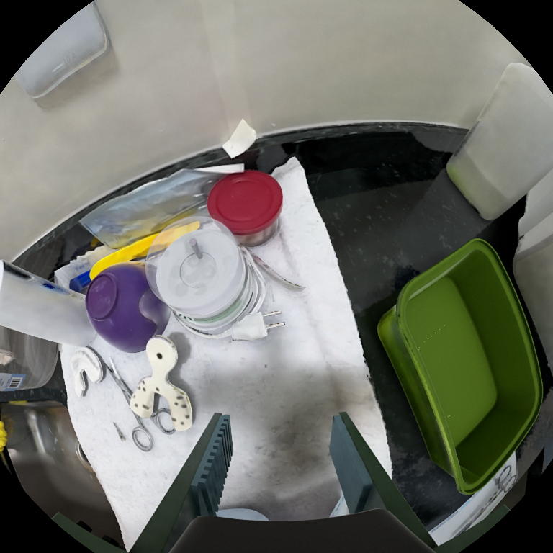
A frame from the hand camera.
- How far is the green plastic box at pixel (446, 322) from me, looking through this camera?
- 0.200 meters
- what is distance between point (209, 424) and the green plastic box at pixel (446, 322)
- 0.247 meters
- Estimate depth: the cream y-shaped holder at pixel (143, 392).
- 0.183 meters
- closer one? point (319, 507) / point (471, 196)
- Point (319, 507)
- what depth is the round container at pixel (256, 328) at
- 0.211 meters
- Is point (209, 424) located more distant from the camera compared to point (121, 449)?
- No
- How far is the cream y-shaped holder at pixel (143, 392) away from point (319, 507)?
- 0.227 meters
